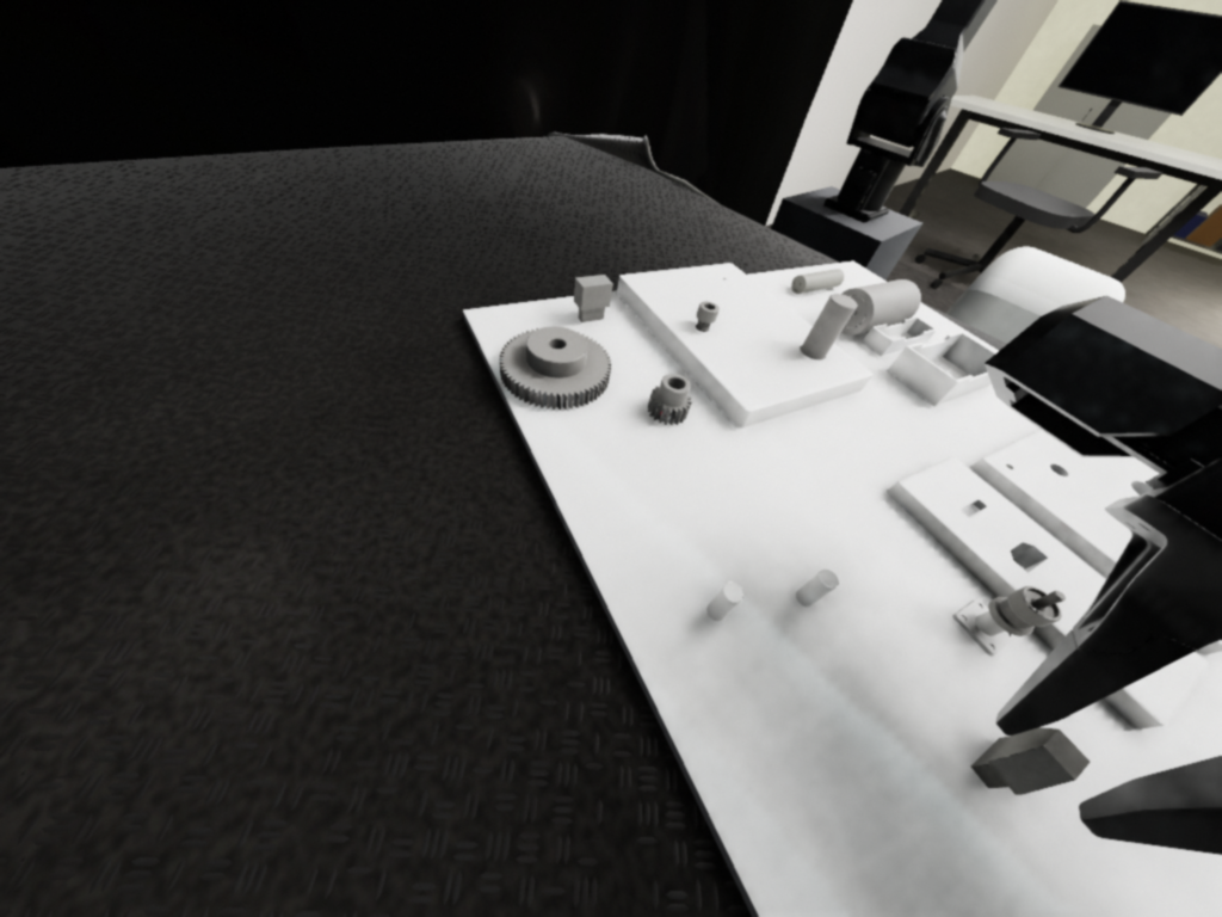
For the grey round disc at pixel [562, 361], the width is 6.0 cm.
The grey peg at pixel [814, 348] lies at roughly 25.9 cm from the camera.
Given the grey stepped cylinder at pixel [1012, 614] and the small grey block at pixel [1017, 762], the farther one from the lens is the grey stepped cylinder.
